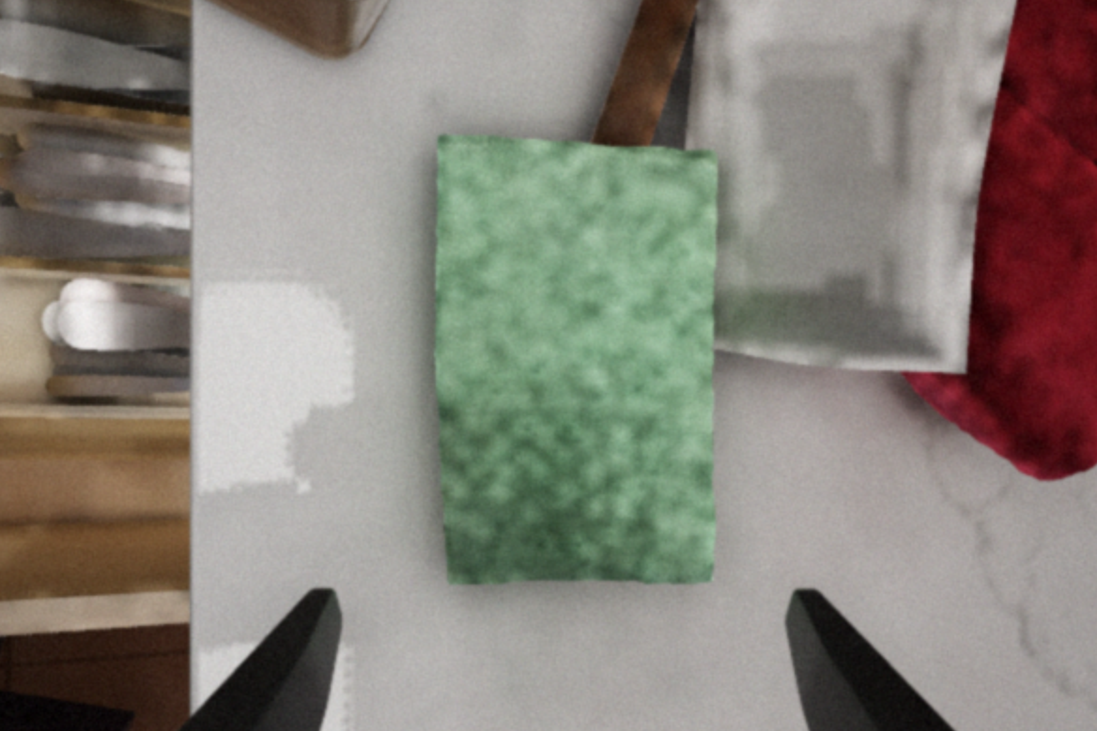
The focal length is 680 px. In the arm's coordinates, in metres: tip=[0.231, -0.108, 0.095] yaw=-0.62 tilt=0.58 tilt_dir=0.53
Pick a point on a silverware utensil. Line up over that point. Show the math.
Silverware utensil: at (30, 57)
Spot straight below the gripper: (519, 546)
Offset right in the picture ≈ -0.181 m
Offset up in the picture ≈ 0.178 m
Picture right, in the arm's axes = (cos(yaw), sin(yaw)) = (cos(-0.62), sin(-0.62)) = (0.814, -0.581)
Picture up, in the arm's axes = (-sin(yaw), cos(yaw)) = (0.581, 0.814)
Move = offset right * picture right + offset up * picture up = -0.181 * (0.814, -0.581) + 0.178 * (0.581, 0.814) = (-0.044, 0.250) m
New position = tip + move = (0.231, -0.108) + (-0.044, 0.250) = (0.187, 0.142) m
Length of the move = sqrt((-0.044)^2 + 0.250^2) = 0.254 m
Lined up already (within 0.02 m)? 0.254 >= 0.02, so no
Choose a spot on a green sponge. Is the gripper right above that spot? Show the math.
Green sponge: at (585, 342)
Spot straight below the gripper: (519, 546)
Offset right in the picture ≈ 0.016 m
Offset up in the picture ≈ 0.050 m
Picture right, in the arm's axes = (cos(yaw), sin(yaw)) = (cos(-0.62), sin(-0.62)) = (0.814, -0.581)
Picture up, in the arm's axes = (-sin(yaw), cos(yaw)) = (0.581, 0.814)
Move = offset right * picture right + offset up * picture up = 0.016 * (0.814, -0.581) + 0.050 * (0.581, 0.814) = (0.042, 0.031) m
New position = tip + move = (0.231, -0.108) + (0.042, 0.031) = (0.273, -0.077) m
Length of the move = sqrt(0.042^2 + 0.031^2) = 0.052 m
Lined up (within 0.02 m)? 0.052 >= 0.02, so no
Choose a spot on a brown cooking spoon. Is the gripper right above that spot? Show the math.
Brown cooking spoon: at (675, 12)
Spot straight below the gripper: (519, 546)
Offset right in the picture ≈ 0.045 m
Offset up in the picture ≈ 0.139 m
Picture right, in the arm's axes = (cos(yaw), sin(yaw)) = (cos(-0.62), sin(-0.62)) = (0.814, -0.581)
Picture up, in the arm's axes = (-sin(yaw), cos(yaw)) = (0.581, 0.814)
Move = offset right * picture right + offset up * picture up = 0.045 * (0.814, -0.581) + 0.139 * (0.581, 0.814) = (0.117, 0.087) m
New position = tip + move = (0.231, -0.108) + (0.117, 0.087) = (0.348, -0.021) m
Length of the move = sqrt(0.117^2 + 0.087^2) = 0.146 m
Lined up (within 0.02 m)? 0.146 >= 0.02, so no
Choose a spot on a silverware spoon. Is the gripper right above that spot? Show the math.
Silverware spoon: at (123, 318)
Spot straight below the gripper: (519, 546)
Offset right in the picture ≈ -0.147 m
Offset up in the picture ≈ 0.062 m
Picture right, in the arm's axes = (cos(yaw), sin(yaw)) = (cos(-0.62), sin(-0.62)) = (0.814, -0.581)
Picture up, in the arm's axes = (-sin(yaw), cos(yaw)) = (0.581, 0.814)
Move = offset right * picture right + offset up * picture up = -0.147 * (0.814, -0.581) + 0.062 * (0.581, 0.814) = (-0.084, 0.136) m
New position = tip + move = (0.231, -0.108) + (-0.084, 0.136) = (0.147, 0.028) m
Length of the move = sqrt((-0.084)^2 + 0.136^2) = 0.160 m
Lined up (within 0.02 m)? 0.160 >= 0.02, so no
